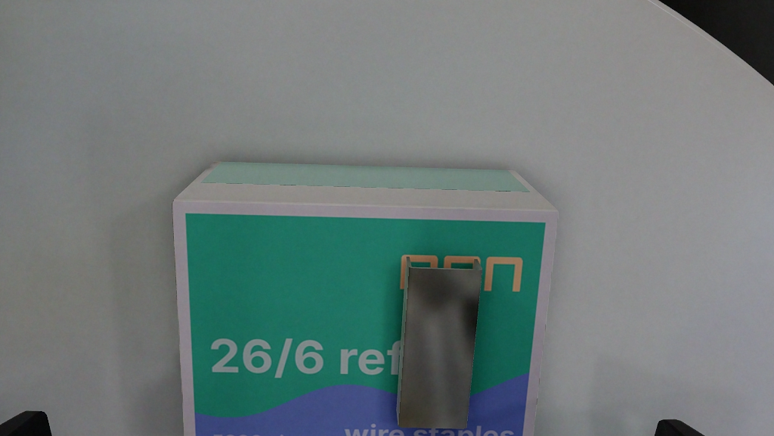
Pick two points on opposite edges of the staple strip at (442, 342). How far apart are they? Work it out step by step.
True size ~ 1.3 cm
Edges: (400, 340), (474, 345)
Apparent size = sqrt((474 - 400)**2 + (345 - 340)**2) = 74 px
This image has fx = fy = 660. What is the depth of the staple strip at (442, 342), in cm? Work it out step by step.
Distance = focal length * true size / apparent size = 660 * 1.3 / 74 = 11.6 cm
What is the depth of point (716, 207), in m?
0.150
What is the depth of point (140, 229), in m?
0.146
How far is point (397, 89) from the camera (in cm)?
14.0
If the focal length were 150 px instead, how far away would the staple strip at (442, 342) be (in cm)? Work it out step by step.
Distance = focal length * true size / apparent size = 150 * 1.3 / 74 = 2.6 cm
